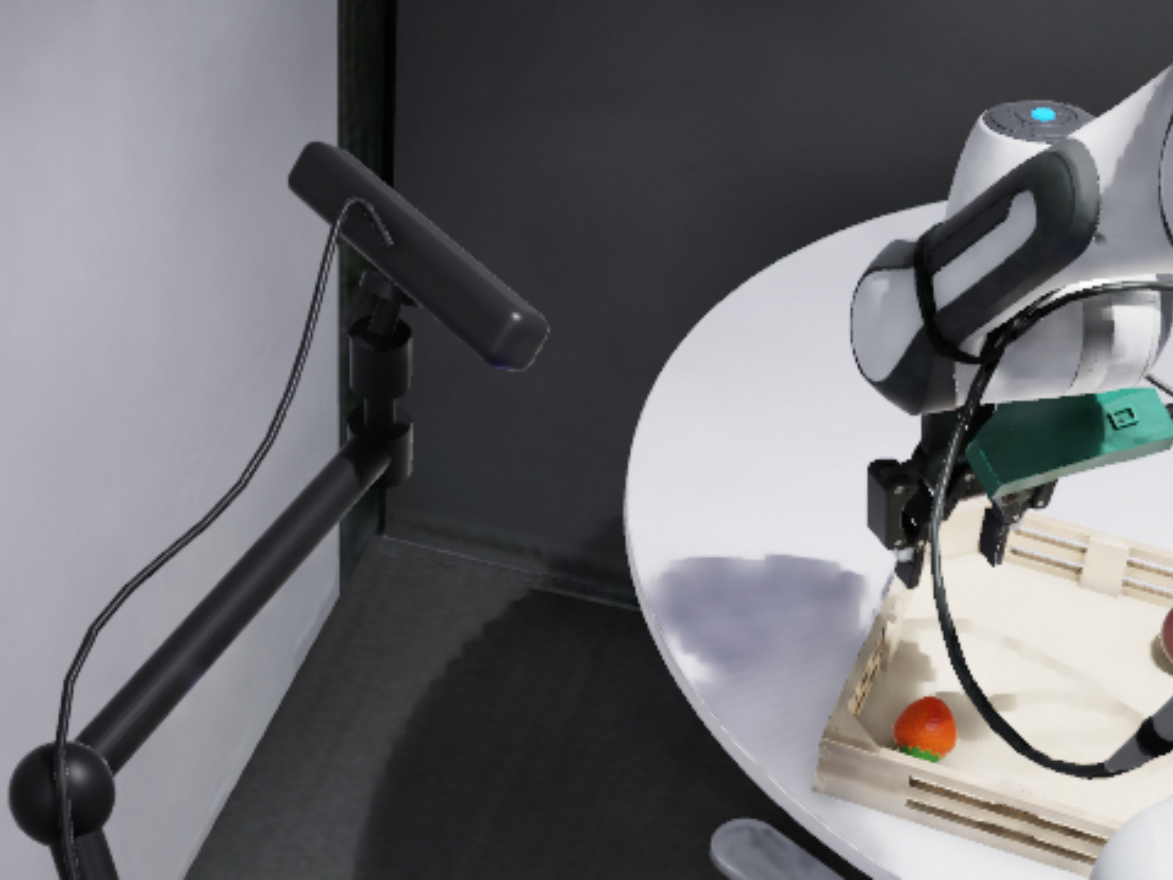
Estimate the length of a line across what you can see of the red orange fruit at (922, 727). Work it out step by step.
True size ~ 4.2 cm
Endpoints: (904, 709), (947, 752)
Size in the image = sqrt((947 - 904)**2 + (752 - 709)**2) = 61 px
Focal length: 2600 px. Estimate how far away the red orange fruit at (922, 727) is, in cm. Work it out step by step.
Depth = focal length * true size / size in the image = 2600 * 4.2 / 61 = 179.0 cm
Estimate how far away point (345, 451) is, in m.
1.266
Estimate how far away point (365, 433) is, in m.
1.278
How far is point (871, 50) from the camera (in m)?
2.567
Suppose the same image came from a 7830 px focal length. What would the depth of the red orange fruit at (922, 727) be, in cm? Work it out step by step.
Depth = focal length * true size / size in the image = 7830 * 4.2 / 61 = 539.1 cm
